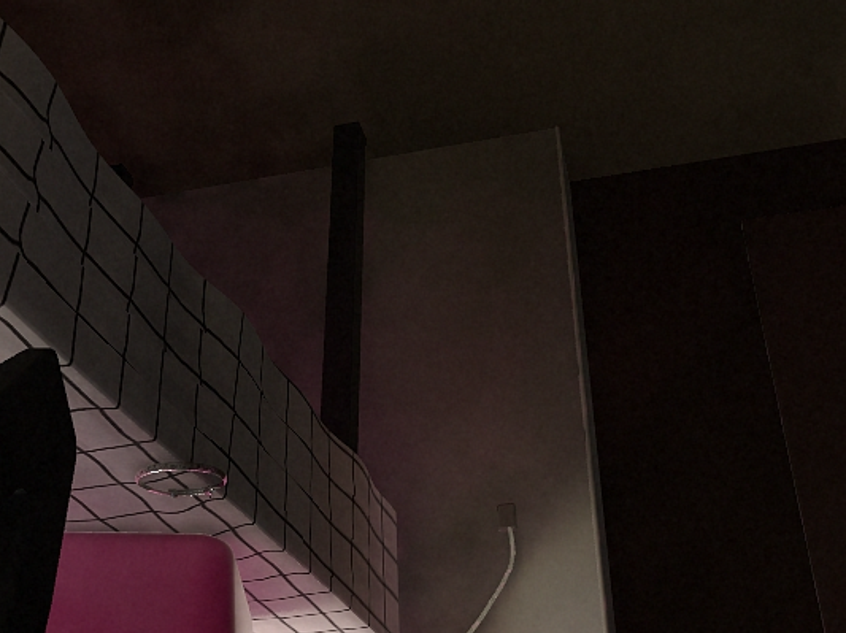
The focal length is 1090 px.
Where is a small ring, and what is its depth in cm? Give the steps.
Location: (167, 464)
Edges: (135, 479), (226, 479)
Size in the image = 226 − 135 = 91 px
True size ≈ 5.4 cm
Distance = focal length × true size / size in the image = 1090 × 5.4 / 91 = 64.7 cm
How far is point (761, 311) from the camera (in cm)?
137.7
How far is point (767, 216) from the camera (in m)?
1.45
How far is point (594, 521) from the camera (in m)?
1.18
